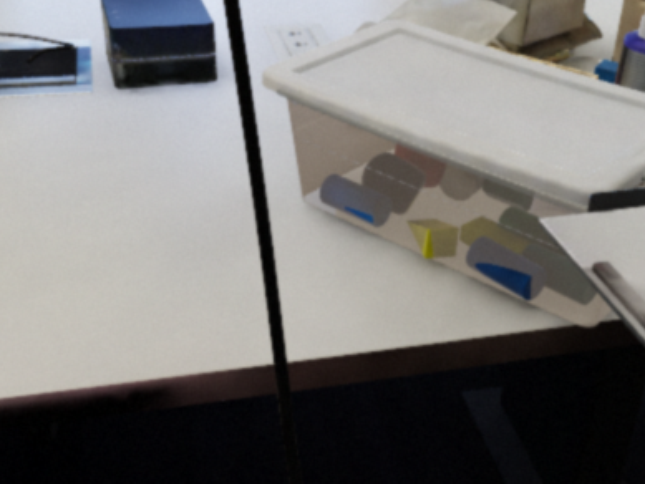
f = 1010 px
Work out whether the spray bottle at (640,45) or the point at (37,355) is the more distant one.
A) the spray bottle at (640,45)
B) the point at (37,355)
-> A)
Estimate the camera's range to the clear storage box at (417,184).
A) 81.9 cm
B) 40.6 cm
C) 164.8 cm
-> A)
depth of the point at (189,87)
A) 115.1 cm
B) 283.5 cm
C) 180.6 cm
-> A)
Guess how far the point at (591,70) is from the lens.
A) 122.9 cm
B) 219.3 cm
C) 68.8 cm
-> A)
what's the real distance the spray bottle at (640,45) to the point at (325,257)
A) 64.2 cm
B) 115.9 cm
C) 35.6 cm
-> C)
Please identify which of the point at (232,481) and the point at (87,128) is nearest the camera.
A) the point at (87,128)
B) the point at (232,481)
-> A)
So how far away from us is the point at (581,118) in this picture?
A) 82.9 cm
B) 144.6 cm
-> A)
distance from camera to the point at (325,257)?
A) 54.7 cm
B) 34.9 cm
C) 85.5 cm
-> C)
